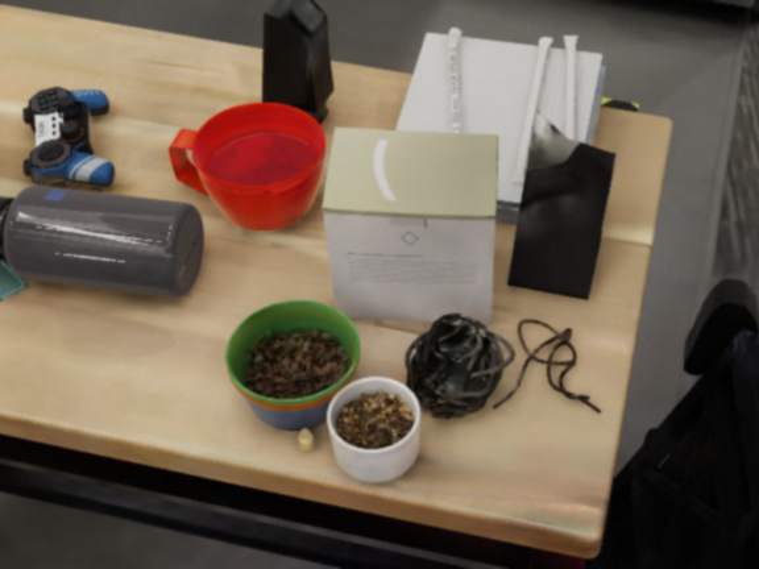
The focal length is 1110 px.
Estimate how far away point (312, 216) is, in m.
1.20
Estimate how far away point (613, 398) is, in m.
1.06
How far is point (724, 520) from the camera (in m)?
1.34
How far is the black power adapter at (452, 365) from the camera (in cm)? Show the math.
Real size ≈ 10.0 cm
Edge pixels: (423, 413), (480, 322)
Size in the image = √((480 - 423)² + (413 - 322)²) = 107 px
Depth = focal length × real size / size in the image = 1110 × 10.0 / 107 = 103.7 cm
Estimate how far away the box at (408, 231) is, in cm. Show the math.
Real size ≈ 18.7 cm
Edge pixels: (404, 319), (413, 131)
Size in the image = √((413 - 404)² + (319 - 131)²) = 188 px
Depth = focal length × real size / size in the image = 1110 × 18.7 / 188 = 110.4 cm
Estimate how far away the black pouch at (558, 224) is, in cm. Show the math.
Real size ≈ 16.0 cm
Edge pixels: (546, 292), (575, 141)
Size in the image = √((575 - 546)² + (292 - 141)²) = 154 px
Depth = focal length × real size / size in the image = 1110 × 16.0 / 154 = 115.3 cm
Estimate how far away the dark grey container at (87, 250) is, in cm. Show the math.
Real size ≈ 18.6 cm
Edge pixels: (4, 229), (202, 252)
Size in the image = √((202 - 4)² + (252 - 229)²) = 199 px
Depth = focal length × real size / size in the image = 1110 × 18.6 / 199 = 103.7 cm
